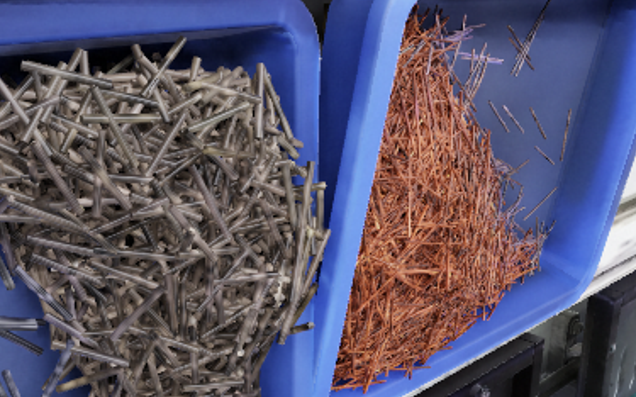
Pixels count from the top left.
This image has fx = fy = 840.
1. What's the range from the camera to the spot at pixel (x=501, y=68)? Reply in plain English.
Its depth is about 38.5 cm.
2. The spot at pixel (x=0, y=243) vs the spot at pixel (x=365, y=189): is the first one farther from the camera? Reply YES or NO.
NO
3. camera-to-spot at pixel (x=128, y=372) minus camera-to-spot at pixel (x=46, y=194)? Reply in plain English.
Depth difference is 3.5 cm.
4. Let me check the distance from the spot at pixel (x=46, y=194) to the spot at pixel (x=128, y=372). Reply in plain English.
roughly 6.7 cm
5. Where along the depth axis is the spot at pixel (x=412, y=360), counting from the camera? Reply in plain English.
Roughly 36.2 cm.
